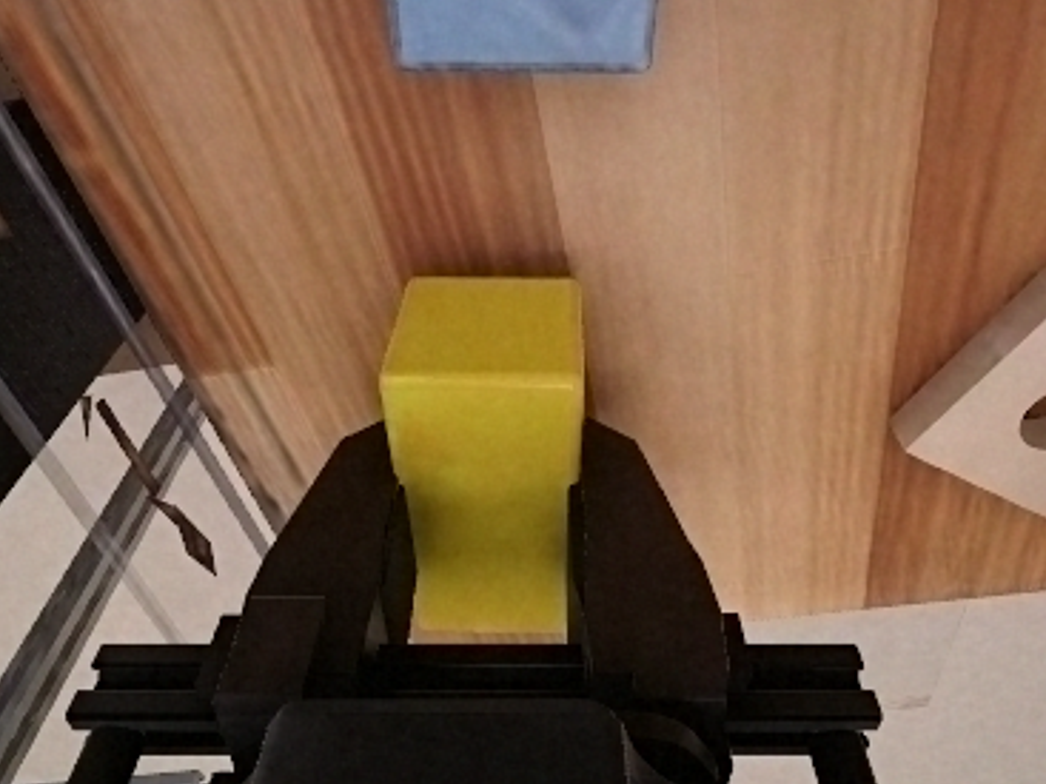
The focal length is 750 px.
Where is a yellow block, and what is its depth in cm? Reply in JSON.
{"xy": [491, 369], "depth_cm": 10.4}
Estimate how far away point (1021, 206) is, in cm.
12.8
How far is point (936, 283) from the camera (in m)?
0.138
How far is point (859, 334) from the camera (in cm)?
14.5
